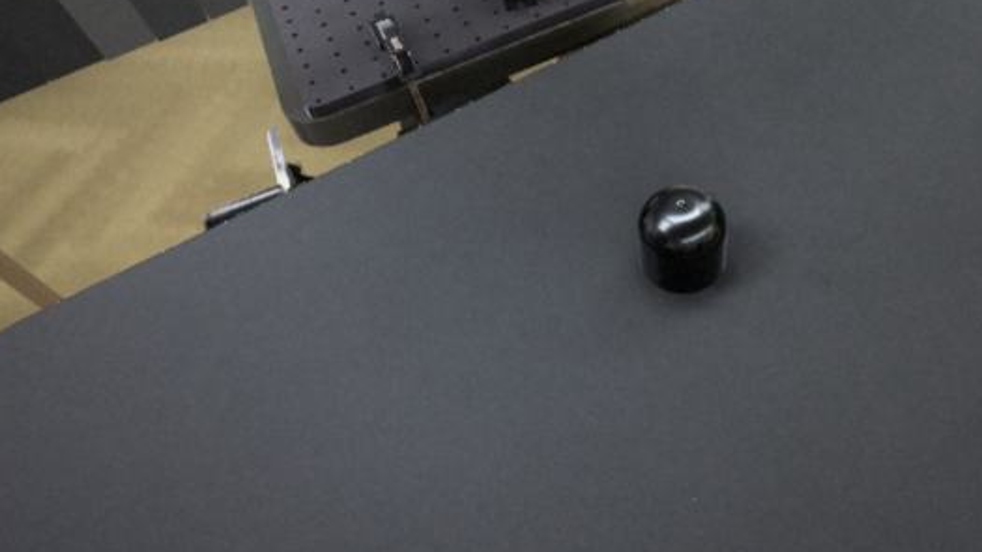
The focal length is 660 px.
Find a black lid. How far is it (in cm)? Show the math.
Pixel: (676, 223)
Endpoints: (682, 185), (682, 293)
Size in the image = 293 − 185 = 108 px
Physical size ≈ 6.5 cm
Depth = focal length × physical size / size in the image = 660 × 6.5 / 108 = 39.7 cm
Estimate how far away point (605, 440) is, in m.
0.35
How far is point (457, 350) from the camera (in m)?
0.40
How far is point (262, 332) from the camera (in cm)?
42.9
